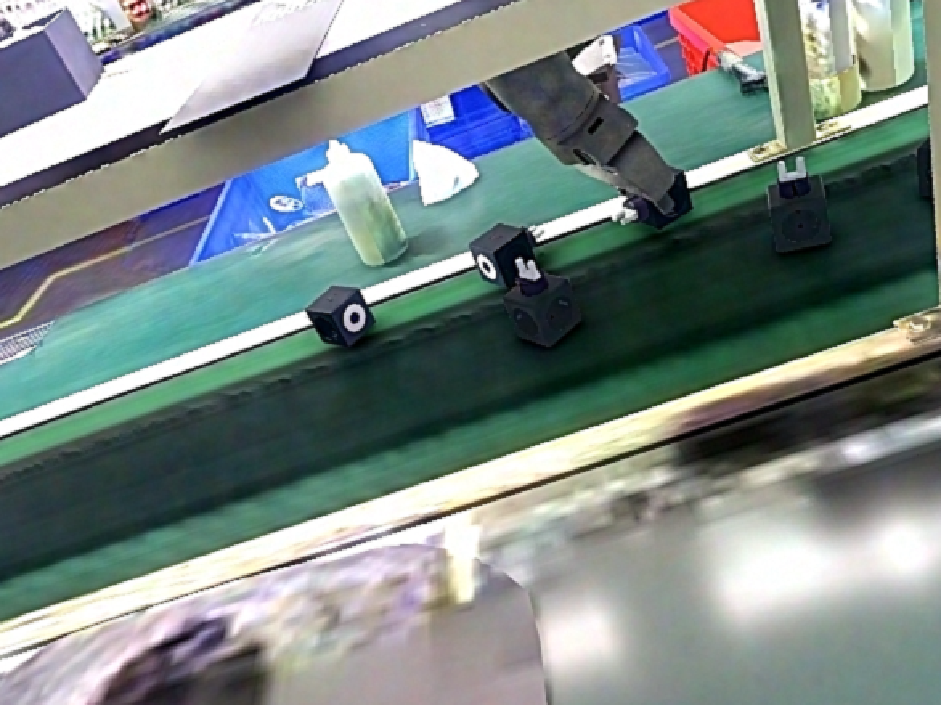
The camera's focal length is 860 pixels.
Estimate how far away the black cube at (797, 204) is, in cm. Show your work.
Physical span ≈ 8.2 cm
Edge pixels: (791, 171), (805, 246)
Span in the image = √((805 - 791)² + (246 - 171)²) = 76 px
Distance from the camera = focal length · physical span / span in the image = 860 · 8.2 / 76 = 92.8 cm
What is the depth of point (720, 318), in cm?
88.8
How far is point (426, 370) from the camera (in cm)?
100.7
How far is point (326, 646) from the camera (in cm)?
71.1
